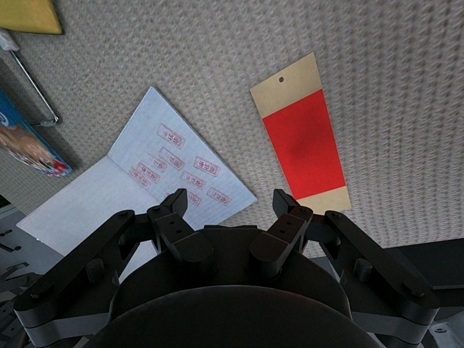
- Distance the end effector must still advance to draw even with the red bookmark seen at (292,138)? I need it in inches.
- approximately 2.0 inches
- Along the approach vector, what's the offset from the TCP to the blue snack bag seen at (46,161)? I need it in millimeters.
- approximately 100 millimeters
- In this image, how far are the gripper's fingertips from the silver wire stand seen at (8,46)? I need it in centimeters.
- approximately 33.2 centimeters
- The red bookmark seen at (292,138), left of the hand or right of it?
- right
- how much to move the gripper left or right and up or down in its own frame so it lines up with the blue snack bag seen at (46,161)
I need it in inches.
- left 11.7 inches / up 0.6 inches
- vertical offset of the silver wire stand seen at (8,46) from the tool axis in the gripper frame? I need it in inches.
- up 6.5 inches
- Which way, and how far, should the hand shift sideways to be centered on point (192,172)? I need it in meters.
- left 0.058 meters
